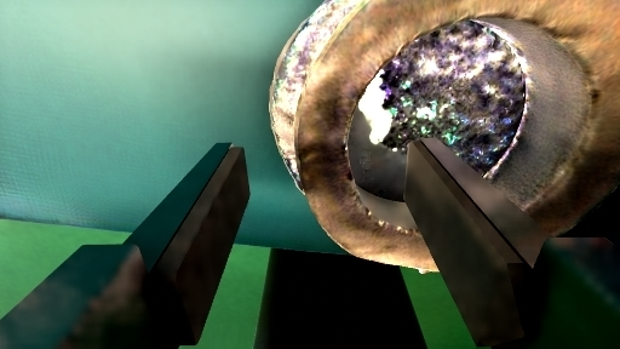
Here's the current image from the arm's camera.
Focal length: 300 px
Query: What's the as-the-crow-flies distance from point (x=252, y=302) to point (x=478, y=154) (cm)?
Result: approximately 128.4 centimetres
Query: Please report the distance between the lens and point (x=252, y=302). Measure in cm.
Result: approximately 124.6 centimetres
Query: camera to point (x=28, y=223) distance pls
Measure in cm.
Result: approximately 107.3 centimetres
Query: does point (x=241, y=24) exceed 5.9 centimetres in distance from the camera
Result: yep
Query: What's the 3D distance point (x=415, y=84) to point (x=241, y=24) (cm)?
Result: approximately 6.6 centimetres
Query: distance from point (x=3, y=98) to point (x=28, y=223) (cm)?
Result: approximately 130.6 centimetres
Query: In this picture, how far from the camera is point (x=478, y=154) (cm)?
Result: approximately 11.7 centimetres
